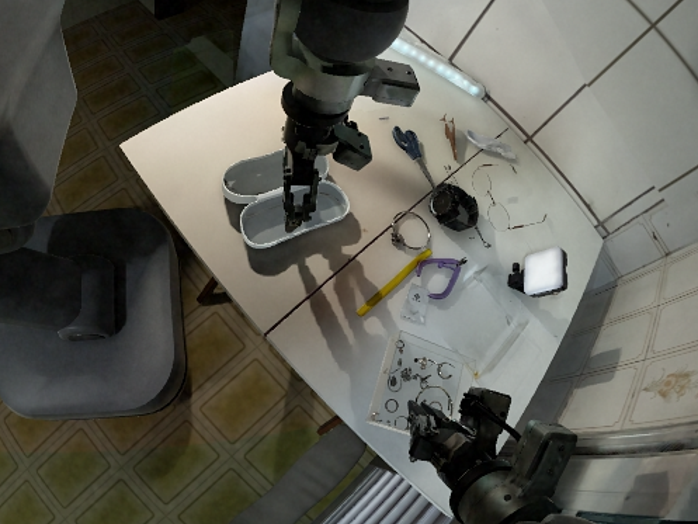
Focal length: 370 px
[INFO] measured distance the white led bar lamp at column 416, row 55 to the surface at column 106, row 381: 1.055 meters
[INFO] the white led bar lamp at column 416, row 55 z distance from camera: 0.753 meters
[INFO] the yellow flat stick at column 377, row 297-the surface at column 106, row 381 closer to camera: the yellow flat stick at column 377, row 297
[INFO] the surface at column 13, row 347 camera distance: 0.672 meters
